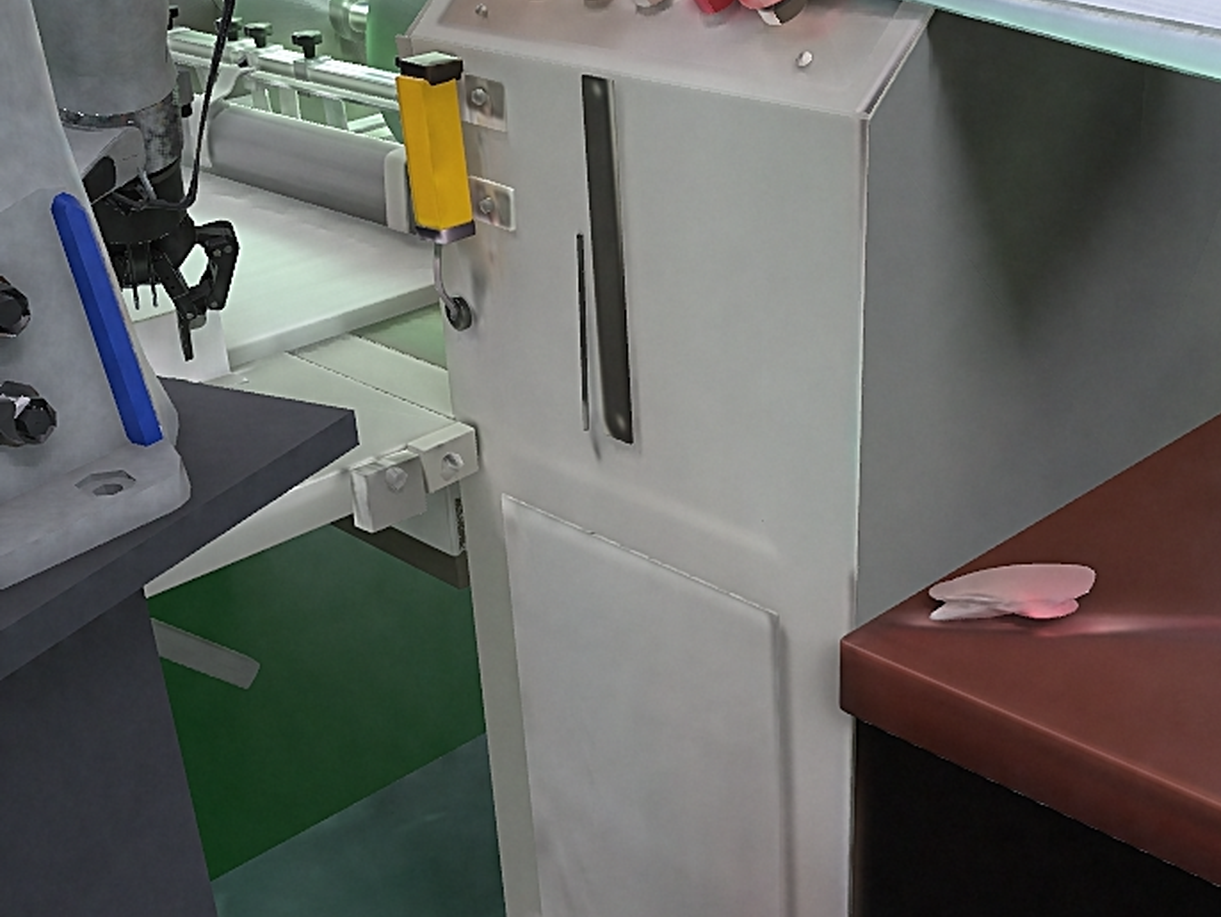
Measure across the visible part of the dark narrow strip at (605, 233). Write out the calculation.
Physical size: about 23.0 cm
Edges: (597, 76), (616, 439)
Size in the image = sqrt((616 - 597)^2 + (439 - 76)^2) = 363 px
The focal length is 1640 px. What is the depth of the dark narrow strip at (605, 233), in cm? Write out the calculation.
Distance = focal length * physical size / size in the image = 1640 * 23.0 / 363 = 103.9 cm
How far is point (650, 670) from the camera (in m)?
1.157
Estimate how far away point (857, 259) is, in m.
0.884
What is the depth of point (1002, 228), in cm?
96.8
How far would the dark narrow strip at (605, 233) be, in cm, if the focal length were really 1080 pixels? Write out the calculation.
Distance = focal length * physical size / size in the image = 1080 * 23.0 / 363 = 68.4 cm
